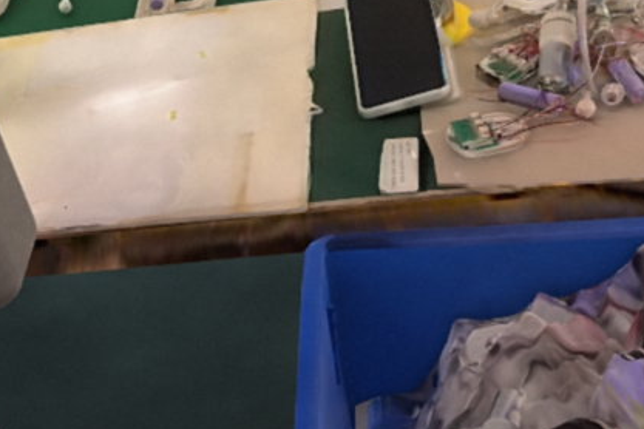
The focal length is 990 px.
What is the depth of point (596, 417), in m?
0.632
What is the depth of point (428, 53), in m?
0.845
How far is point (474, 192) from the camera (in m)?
0.750
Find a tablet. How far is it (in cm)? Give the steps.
Position in the image: (386, 47)
Edge pixels: (350, 54), (438, 35)
Size in pixels = √((438 − 350)² + (54 − 35)²) = 90 px
Physical size ≈ 7.6 cm
Distance from the camera = focal length × physical size / size in pixels = 990 × 7.6 / 90 = 83.6 cm
